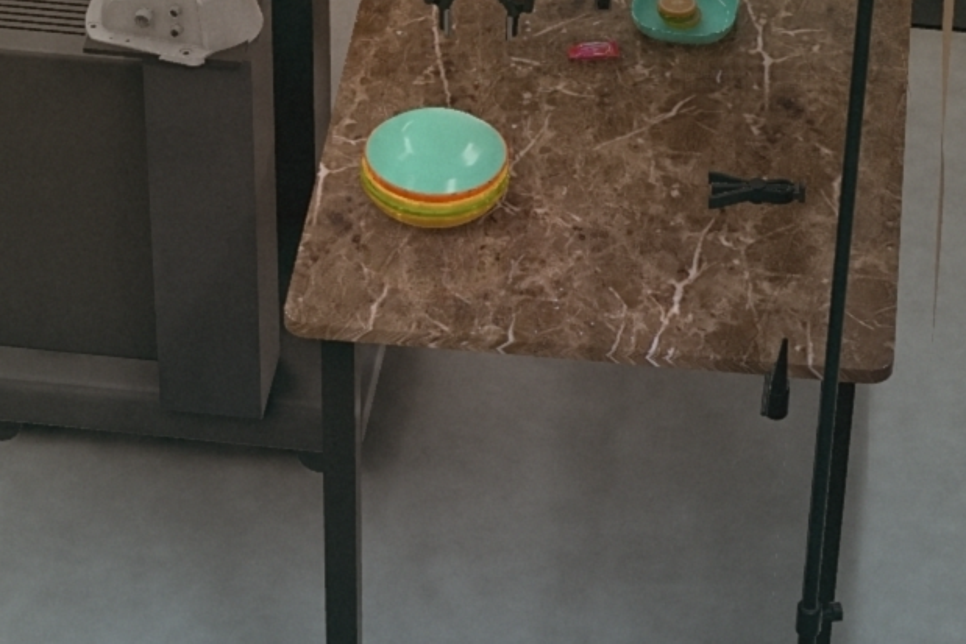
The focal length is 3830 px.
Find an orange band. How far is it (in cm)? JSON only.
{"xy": [389, 186], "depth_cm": 448.2}
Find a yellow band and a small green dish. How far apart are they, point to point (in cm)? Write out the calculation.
Yellow band: pixel (489, 191), depth ~ 449.6 cm
Small green dish: pixel (723, 14), depth ~ 489.2 cm
Offset across the image ~ 38.2 cm
Depth offset = 489.2 - 449.6 = 39.6 cm
Total distance = sqrt(offset across the image**2 + depth offset**2) = sqrt(38.2**2 + 39.6**2) = 55.0 cm
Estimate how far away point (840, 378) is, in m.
4.36
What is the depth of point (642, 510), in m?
5.26
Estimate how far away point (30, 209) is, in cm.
513.3
